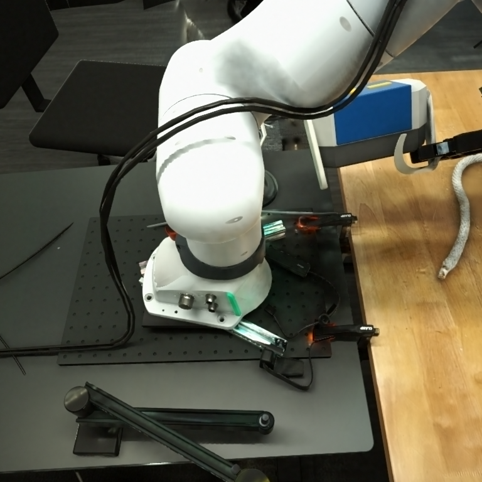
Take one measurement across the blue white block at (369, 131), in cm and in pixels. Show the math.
Real size ≈ 19.7 cm
Edges: (308, 142), (434, 121)
Size in pixels = sqrt((434 - 308)^2 + (142 - 121)^2) = 128 px
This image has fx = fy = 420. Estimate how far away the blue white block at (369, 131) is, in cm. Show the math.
Depth = focal length * real size / size in pixels = 420 * 19.7 / 128 = 64.6 cm
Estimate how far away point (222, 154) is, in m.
0.379
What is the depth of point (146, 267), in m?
0.755
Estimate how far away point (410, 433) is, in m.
0.634
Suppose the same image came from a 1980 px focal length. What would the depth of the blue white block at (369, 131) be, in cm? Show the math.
Depth = focal length * real size / size in pixels = 1980 * 19.7 / 128 = 304.7 cm
